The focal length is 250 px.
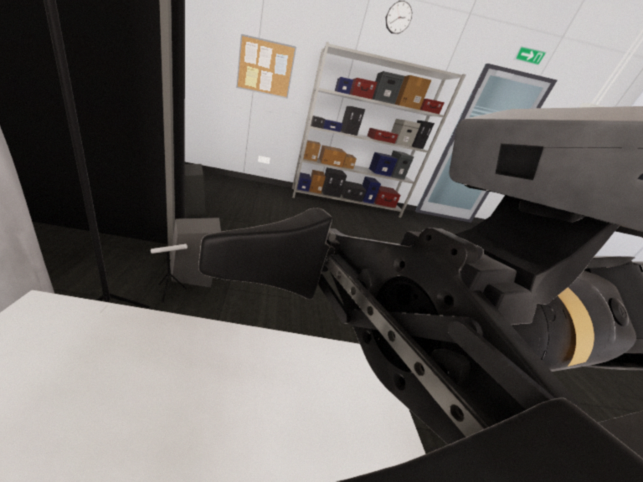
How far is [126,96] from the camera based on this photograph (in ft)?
4.439

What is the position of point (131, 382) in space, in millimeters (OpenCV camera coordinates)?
(-301, 222, 346)

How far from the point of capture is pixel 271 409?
39.0 cm

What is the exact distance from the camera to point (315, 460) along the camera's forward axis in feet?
1.163

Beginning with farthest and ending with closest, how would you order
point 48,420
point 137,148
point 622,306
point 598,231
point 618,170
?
point 137,148 > point 48,420 > point 622,306 > point 598,231 > point 618,170

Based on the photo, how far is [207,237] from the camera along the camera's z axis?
11.6cm

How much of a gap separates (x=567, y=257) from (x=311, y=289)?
11.0cm

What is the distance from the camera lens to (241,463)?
32.0 centimetres

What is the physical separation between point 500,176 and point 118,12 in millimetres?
1981

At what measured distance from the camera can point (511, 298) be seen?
0.099m

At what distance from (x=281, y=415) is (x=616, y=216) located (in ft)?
1.436

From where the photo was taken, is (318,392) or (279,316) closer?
(318,392)

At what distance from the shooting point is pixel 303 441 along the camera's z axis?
0.369m

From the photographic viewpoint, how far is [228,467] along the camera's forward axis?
0.310m

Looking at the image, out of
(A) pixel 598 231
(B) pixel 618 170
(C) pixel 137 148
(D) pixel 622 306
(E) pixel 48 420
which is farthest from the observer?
(C) pixel 137 148

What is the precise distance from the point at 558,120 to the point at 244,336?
514mm

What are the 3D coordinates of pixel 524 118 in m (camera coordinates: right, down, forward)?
(0.065, -0.041, 0.098)

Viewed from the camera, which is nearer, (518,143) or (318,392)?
(518,143)

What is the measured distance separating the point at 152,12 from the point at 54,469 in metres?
1.869

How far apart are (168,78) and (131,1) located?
0.455m

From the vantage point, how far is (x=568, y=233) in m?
0.113

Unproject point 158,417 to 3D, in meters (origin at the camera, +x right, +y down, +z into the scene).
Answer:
(-0.237, 0.253, 0.324)
